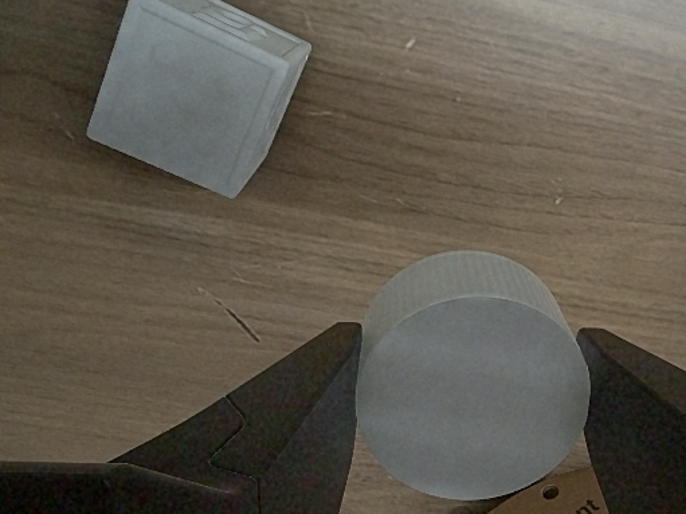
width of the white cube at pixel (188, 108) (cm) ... 6.2
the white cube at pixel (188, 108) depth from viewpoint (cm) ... 21.4
